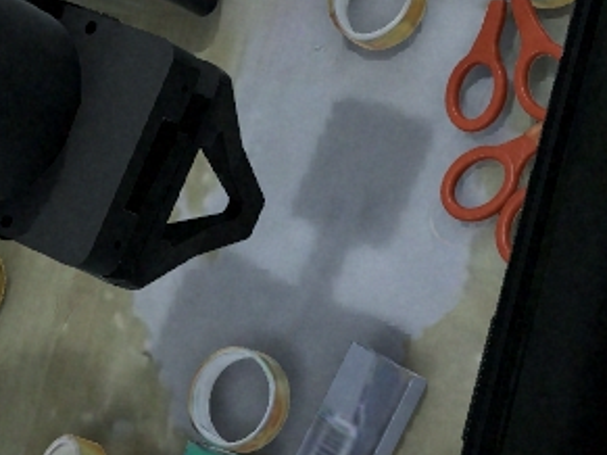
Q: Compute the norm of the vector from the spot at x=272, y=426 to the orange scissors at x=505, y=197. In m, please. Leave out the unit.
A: 0.117
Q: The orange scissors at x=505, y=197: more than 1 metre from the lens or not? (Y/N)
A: N.
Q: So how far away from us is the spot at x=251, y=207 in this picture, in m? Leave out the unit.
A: 0.514
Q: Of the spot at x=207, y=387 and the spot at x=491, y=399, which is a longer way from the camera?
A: spot at x=207, y=387
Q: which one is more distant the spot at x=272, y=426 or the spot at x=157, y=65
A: spot at x=272, y=426
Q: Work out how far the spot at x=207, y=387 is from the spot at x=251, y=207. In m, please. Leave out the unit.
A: 0.111
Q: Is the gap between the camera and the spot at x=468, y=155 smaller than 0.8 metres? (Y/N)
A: Y.
